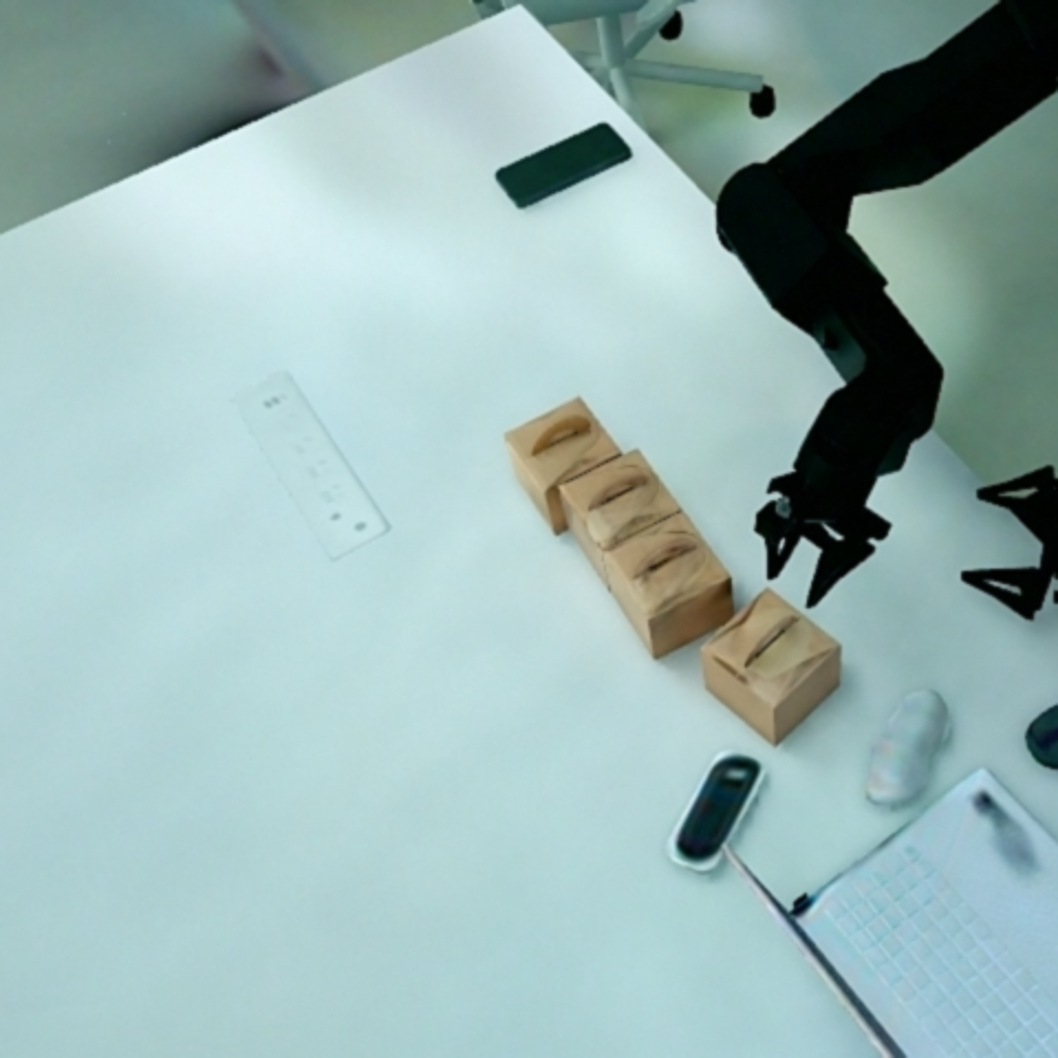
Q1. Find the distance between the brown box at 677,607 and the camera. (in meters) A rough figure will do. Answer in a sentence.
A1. Looking through the camera, the brown box at 677,607 is about 1.5 meters away.

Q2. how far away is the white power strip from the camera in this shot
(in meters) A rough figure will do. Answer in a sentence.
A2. The distance between the camera and the white power strip comes out to 1.7 meters.

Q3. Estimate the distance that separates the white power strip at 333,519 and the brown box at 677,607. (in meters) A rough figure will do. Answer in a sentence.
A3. The estimated distance from the brown box at 677,607 to the white power strip at 333,519 is 0.4 meters.

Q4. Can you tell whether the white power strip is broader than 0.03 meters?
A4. Yes.

